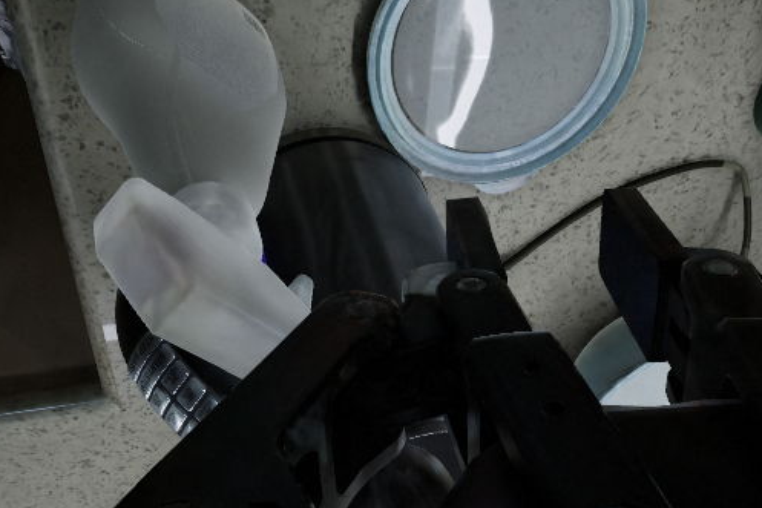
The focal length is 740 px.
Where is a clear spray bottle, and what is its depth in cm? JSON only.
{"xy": [167, 94], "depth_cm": 28.7}
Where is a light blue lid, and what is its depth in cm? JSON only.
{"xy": [515, 89], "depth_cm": 50.8}
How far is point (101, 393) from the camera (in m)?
0.592
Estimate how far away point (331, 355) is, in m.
0.108
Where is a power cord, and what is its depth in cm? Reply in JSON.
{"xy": [637, 183], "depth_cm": 58.1}
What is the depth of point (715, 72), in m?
0.546
